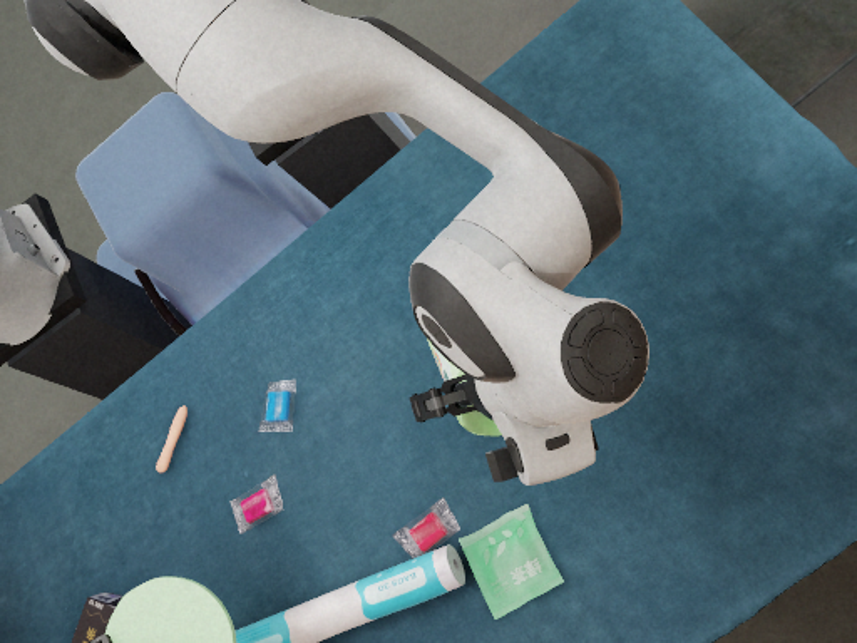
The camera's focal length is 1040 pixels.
Jaw opening for the pink wrapped block near (268, 504) (centimetres)? Just the number.
Answer:
4
Measured side to side, is the green flat packet near (506, 560) larger than 4 centimeters? (Y/N)
Answer:
Y
The tan stick near (176, 422) is how far from the blue wrapped block near (282, 414) (centimetres)? Just the number.
Answer:
16
